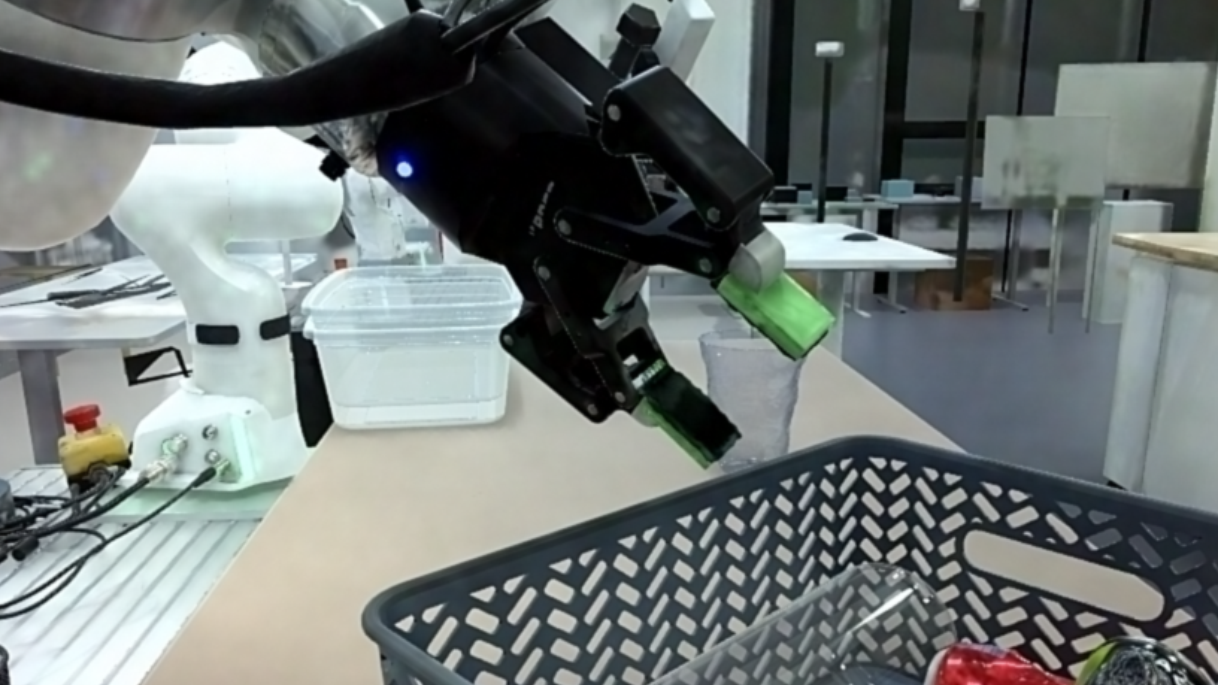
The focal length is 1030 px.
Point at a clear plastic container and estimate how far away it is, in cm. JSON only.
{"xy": [379, 375], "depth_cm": 99.2}
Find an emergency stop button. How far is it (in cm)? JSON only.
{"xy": [102, 449], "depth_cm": 122.3}
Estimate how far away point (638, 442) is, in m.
0.979
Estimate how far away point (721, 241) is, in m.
0.343
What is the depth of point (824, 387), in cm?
119.5
